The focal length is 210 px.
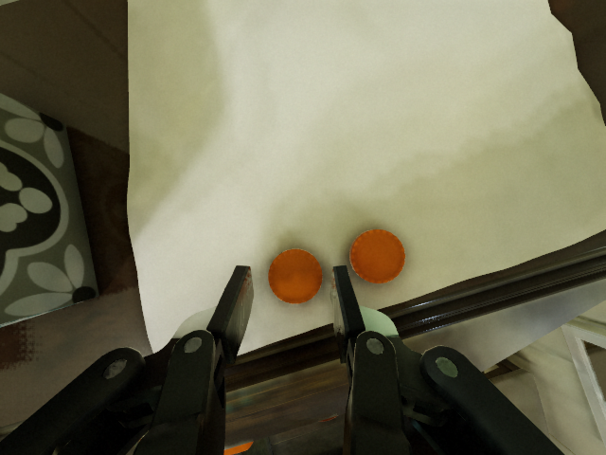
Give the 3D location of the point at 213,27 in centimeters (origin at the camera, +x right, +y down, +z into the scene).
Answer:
(-5.8, -13.0, 13.4)

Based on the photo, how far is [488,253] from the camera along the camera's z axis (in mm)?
128

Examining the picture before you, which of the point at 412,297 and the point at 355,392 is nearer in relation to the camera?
the point at 355,392

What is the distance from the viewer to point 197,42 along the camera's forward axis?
13.4cm

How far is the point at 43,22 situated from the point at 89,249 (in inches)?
6.11

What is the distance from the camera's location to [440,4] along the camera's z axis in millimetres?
135

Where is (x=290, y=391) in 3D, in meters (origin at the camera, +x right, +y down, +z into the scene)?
(-0.010, 0.132, 0.166)

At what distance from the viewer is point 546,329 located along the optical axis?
8.42 inches

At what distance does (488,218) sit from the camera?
0.423 feet

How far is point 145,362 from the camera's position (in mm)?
62

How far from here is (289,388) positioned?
157 millimetres

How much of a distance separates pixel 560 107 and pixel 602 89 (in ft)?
0.11

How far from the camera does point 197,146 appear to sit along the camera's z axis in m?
0.13

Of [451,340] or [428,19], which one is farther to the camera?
[451,340]

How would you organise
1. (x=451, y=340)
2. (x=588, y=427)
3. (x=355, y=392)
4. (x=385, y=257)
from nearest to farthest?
(x=355, y=392)
(x=385, y=257)
(x=451, y=340)
(x=588, y=427)

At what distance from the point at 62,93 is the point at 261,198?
0.15m

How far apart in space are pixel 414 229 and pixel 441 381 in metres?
0.09

